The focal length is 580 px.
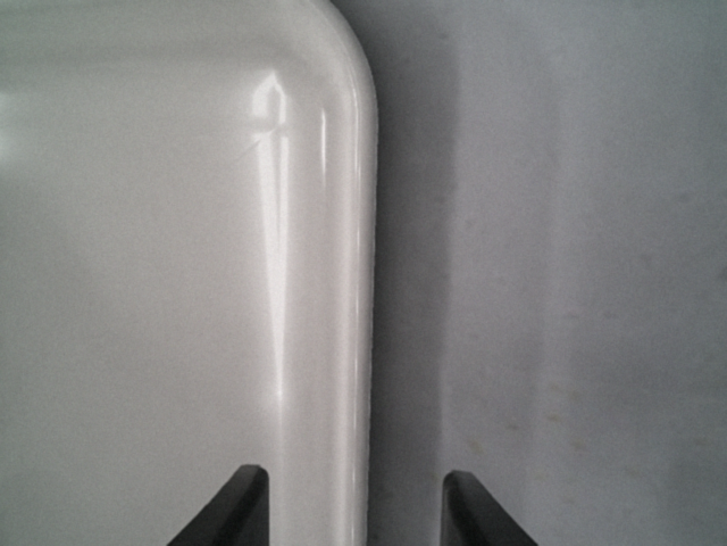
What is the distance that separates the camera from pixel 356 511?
0.417ft

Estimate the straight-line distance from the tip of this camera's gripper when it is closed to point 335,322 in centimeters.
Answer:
4.3

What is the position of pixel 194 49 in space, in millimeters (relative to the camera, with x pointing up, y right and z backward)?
(51, -39, -134)

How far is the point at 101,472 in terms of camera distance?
0.180 meters

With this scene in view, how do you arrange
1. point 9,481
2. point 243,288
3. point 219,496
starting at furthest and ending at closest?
point 9,481 → point 243,288 → point 219,496

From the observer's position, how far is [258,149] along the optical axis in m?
0.137

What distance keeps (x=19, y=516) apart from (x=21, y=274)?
8.8cm

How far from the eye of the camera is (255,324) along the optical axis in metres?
0.147

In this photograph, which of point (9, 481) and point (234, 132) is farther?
point (9, 481)

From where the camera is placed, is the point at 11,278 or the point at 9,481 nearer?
the point at 11,278

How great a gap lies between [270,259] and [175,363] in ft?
0.145

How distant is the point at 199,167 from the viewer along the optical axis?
144 millimetres

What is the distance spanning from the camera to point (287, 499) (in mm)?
154

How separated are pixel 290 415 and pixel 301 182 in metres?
0.059

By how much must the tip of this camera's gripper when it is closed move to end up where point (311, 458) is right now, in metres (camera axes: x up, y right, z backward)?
(-0.004, -0.012, -0.042)

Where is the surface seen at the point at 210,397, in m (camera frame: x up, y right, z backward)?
(-0.034, -0.041, -0.157)

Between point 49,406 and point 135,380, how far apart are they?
3.9cm

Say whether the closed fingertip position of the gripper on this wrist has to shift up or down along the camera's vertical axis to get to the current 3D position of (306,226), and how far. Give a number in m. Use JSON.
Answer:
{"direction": "up", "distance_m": 0.054}

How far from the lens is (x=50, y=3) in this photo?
0.430 ft

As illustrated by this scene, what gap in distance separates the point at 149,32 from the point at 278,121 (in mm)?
36

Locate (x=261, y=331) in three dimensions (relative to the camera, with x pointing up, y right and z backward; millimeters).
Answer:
(-15, -26, -147)

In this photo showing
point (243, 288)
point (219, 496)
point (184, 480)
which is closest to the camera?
point (219, 496)

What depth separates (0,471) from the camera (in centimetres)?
19.9

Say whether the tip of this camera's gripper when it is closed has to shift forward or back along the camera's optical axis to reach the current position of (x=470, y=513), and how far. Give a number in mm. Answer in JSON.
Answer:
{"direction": "back", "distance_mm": 21}

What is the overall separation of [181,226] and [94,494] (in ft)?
0.314

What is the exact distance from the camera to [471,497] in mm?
90
